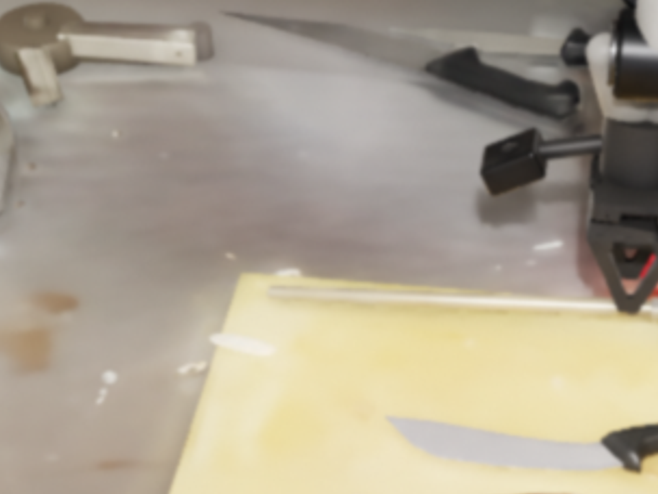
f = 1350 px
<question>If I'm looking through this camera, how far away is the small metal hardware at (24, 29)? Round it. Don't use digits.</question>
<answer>One hundred thirty centimetres</answer>
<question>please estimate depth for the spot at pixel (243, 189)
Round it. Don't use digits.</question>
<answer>One hundred sixteen centimetres</answer>
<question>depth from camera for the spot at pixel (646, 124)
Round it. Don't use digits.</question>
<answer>Eighty-seven centimetres</answer>
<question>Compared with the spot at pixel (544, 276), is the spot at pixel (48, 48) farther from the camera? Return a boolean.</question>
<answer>True</answer>
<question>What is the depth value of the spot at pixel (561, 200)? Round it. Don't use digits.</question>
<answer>One hundred thirteen centimetres</answer>
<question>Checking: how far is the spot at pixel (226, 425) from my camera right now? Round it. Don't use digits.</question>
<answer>Ninety-three centimetres</answer>
